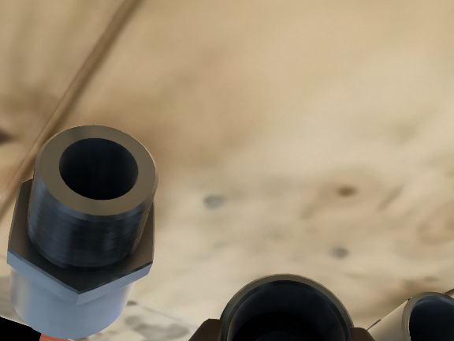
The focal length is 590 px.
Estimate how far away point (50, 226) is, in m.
0.10
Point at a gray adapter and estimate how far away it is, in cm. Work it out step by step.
Pixel: (87, 270)
Opposite edges: (10, 227), (154, 237)
Size in pixels = sqrt((154 - 10)**2 + (237 - 227)**2) = 144 px
Actual size ~ 2.6 cm
Depth = focal length * actual size / size in pixels = 590 * 2.6 / 144 = 10.7 cm
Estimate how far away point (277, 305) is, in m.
0.12
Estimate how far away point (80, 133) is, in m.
0.10
